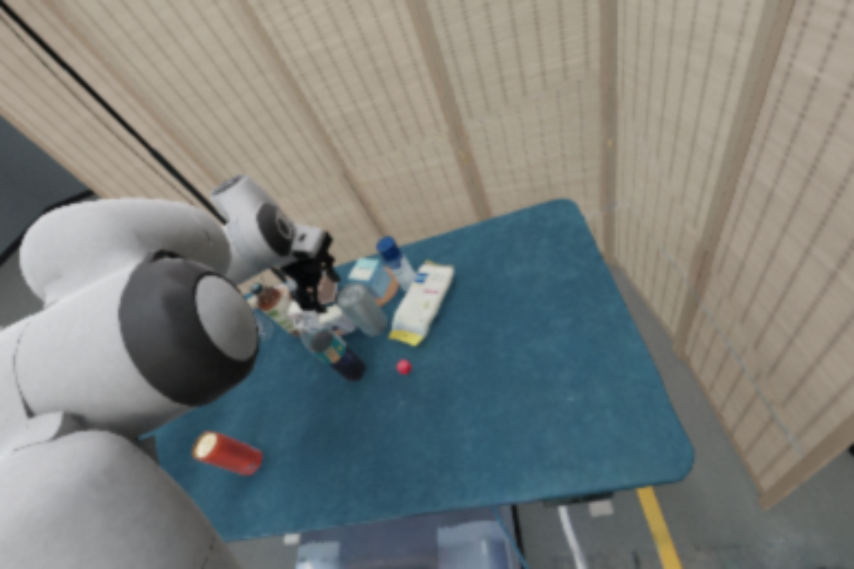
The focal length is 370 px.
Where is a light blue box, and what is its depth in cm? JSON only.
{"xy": [377, 279], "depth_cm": 99.0}
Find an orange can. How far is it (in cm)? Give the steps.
Pixel: (241, 451)
Edge pixels: (195, 442), (260, 463)
Size in the image = √((260 - 195)² + (463 - 442)²) = 68 px
Real size ≈ 14.3 cm
Depth = focal length · real size / size in the image = 370 · 14.3 / 68 = 77.8 cm
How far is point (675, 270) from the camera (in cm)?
114.8
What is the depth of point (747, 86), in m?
0.655
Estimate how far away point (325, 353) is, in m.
0.774
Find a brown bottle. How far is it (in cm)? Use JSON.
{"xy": [268, 298], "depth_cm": 93.1}
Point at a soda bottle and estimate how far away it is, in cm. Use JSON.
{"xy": [333, 349], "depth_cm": 78.3}
